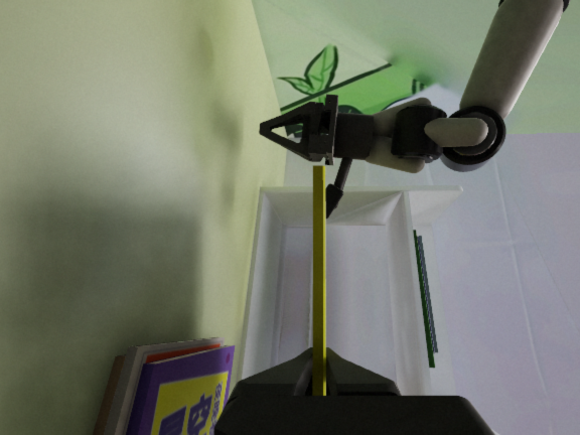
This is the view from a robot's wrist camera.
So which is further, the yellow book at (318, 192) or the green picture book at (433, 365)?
The green picture book.
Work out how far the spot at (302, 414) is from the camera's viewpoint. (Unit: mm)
Approximately 67 millimeters.
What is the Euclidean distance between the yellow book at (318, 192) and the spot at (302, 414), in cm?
Approximately 8.3 centimeters.
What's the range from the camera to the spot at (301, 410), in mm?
Approximately 68 millimeters.
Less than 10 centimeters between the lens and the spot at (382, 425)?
Yes.
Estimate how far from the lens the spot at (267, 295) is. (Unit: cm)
Approximately 52.0 centimeters.
